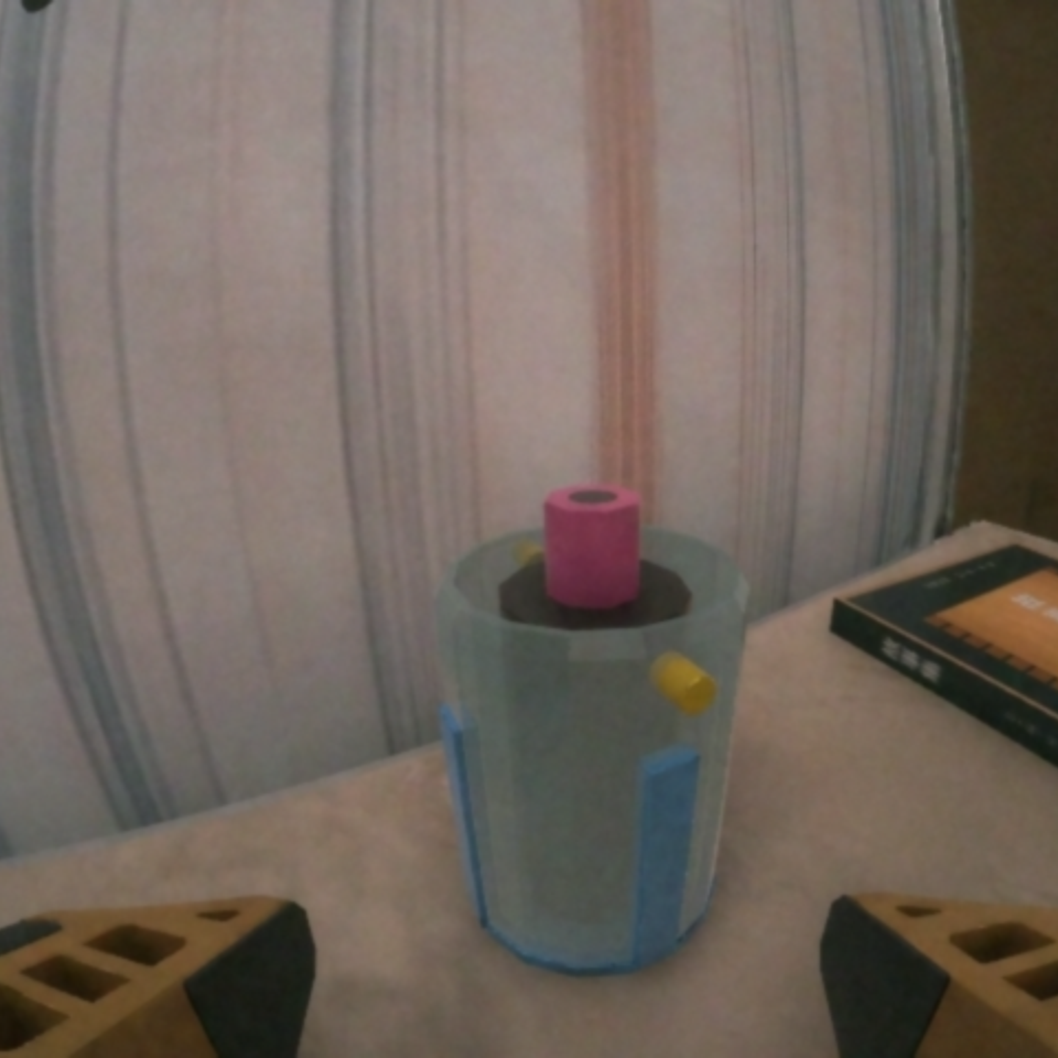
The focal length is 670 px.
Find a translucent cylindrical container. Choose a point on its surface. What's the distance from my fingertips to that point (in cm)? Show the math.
Where the fingertips would meet: pixel (562, 947), depth ≈ 8.3 cm
Translucent cylindrical container: pixel (545, 717), depth ≈ 9.2 cm
Forward = object depth - fingertip depth = 9.2 - 8.3 = 0.9 cm
Right of the fingertips ≈ -0.2 cm
Down from the fingertips ≈ -3.3 cm
Distance = √(forward² + right² + down²) = √(0.9² + (-0.2)² + (-3.3)²) = 3.4 cm
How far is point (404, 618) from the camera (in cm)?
24.9
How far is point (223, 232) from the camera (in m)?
0.178
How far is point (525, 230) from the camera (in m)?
0.235
